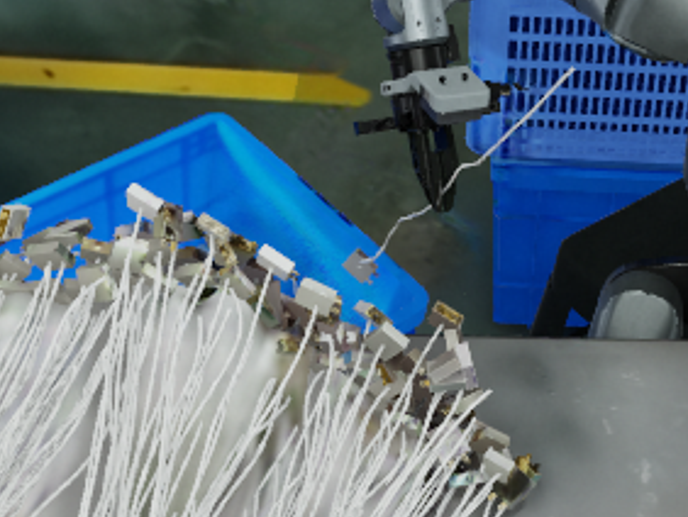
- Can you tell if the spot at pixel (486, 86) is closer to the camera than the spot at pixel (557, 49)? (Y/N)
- Y.
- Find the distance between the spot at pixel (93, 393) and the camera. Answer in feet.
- Approximately 4.4 feet.
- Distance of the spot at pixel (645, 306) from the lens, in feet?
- Approximately 5.3 feet.
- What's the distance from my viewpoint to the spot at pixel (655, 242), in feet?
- Approximately 6.8 feet.
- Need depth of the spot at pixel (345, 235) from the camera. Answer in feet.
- Approximately 6.4 feet.
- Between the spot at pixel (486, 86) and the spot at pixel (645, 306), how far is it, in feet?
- Approximately 1.4 feet.
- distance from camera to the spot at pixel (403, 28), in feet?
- Approximately 4.4 feet.
